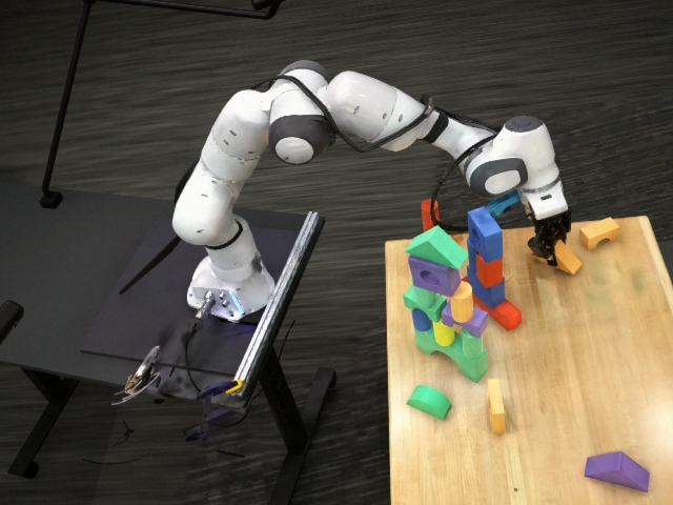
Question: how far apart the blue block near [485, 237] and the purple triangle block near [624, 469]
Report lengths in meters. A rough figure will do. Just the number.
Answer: 0.5

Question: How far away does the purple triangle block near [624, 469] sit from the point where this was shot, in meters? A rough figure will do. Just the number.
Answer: 1.3

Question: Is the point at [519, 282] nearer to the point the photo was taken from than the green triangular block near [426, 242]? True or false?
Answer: False.

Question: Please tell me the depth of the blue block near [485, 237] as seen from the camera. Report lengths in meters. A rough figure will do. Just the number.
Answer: 1.4

